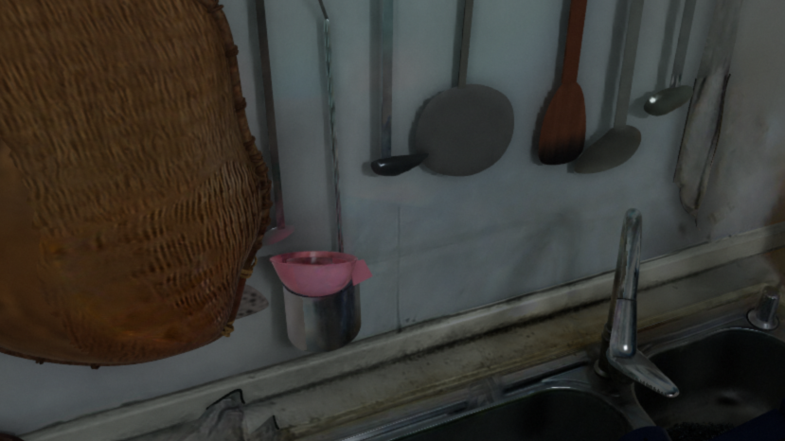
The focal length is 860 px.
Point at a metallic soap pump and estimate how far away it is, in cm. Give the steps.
Position in the image: (768, 296)
Endpoints: (761, 331), (765, 285)
Size in the image = sqrt((765 - 761)^2 + (331 - 285)^2) = 46 px
Actual size ≈ 6.9 cm
Depth = focal length * actual size / size in the image = 860 * 6.9 / 46 = 129.0 cm
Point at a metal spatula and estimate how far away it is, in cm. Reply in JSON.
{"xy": [622, 142], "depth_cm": 115.1}
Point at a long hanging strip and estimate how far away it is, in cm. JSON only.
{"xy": [695, 165], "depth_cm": 126.0}
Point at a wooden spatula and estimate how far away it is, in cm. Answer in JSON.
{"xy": [564, 127], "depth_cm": 110.5}
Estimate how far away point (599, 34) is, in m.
1.084
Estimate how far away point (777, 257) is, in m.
1.440
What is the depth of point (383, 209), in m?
1.080
